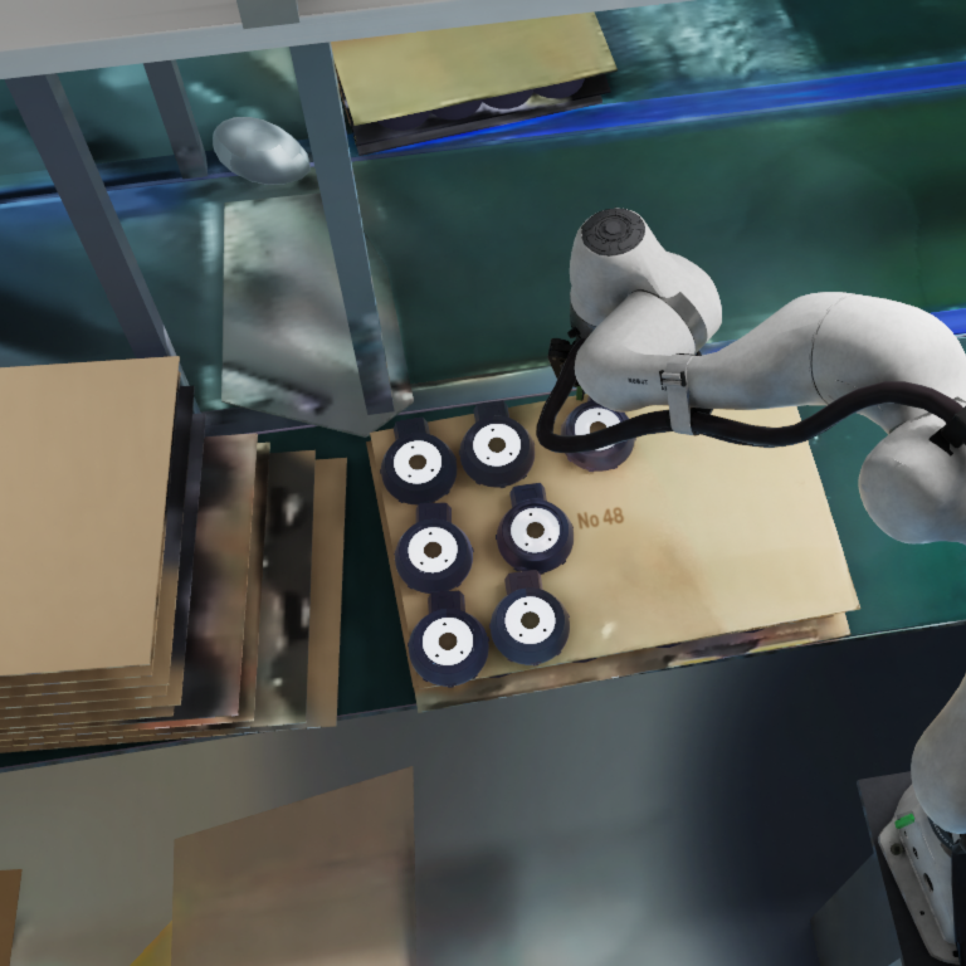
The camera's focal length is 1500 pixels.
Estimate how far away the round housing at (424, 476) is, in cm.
187.0
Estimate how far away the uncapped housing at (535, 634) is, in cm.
176.9
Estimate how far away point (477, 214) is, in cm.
216.1
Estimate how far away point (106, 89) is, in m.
2.243
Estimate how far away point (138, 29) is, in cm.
106.3
